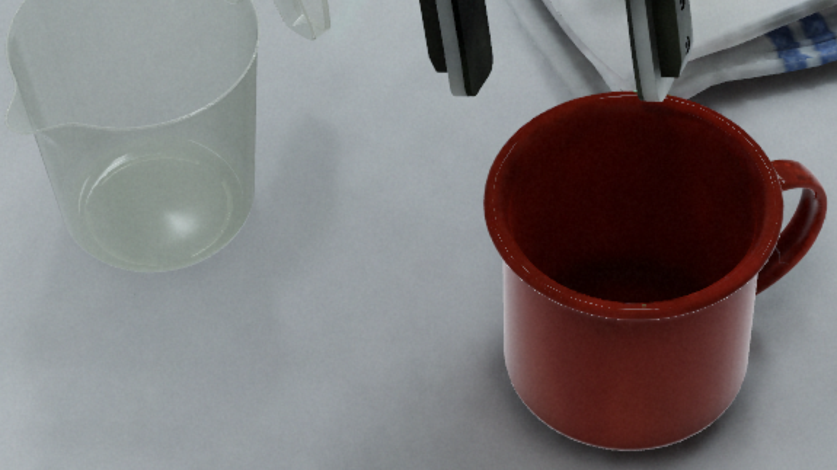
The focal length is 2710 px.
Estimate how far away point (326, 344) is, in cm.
89.4
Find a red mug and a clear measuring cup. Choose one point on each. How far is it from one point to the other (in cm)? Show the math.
Red mug: at (655, 326), depth ~ 80.8 cm
Clear measuring cup: at (152, 170), depth ~ 86.3 cm
Gap across the image ~ 16.3 cm
Depth gap = 86.3 - 80.8 = 5.5 cm
Straight-line distance = sqrt(gap across the image**2 + depth gap**2) = sqrt(16.3**2 + 5.5**2) = 17.2 cm
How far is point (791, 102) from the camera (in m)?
0.961
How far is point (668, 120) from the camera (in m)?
0.851
